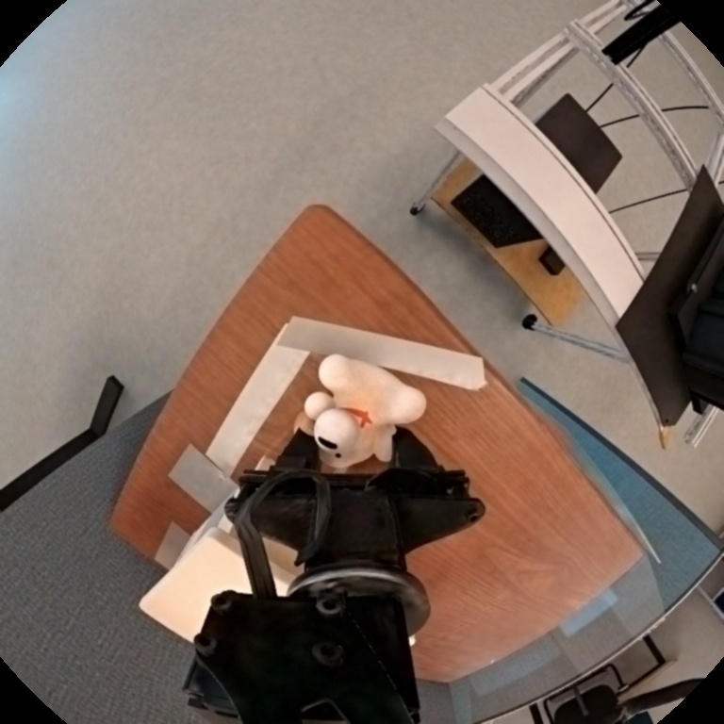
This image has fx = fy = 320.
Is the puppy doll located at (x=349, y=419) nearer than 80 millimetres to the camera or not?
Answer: No.
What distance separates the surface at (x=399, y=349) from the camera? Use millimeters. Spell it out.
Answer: Two hundred eight millimetres.
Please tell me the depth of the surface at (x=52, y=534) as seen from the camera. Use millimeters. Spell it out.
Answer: One hundred ninety millimetres.
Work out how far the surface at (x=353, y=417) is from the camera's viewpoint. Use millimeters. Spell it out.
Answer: One hundred forty-eight millimetres.
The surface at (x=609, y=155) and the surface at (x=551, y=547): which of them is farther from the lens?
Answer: The surface at (x=609, y=155).
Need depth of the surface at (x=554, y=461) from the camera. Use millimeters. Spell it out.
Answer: Two hundred thirty-two millimetres.
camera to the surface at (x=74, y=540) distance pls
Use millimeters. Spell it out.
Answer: Two hundred ten millimetres.
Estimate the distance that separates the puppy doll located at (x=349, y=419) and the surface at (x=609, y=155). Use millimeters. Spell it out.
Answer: Six hundred forty-eight millimetres.
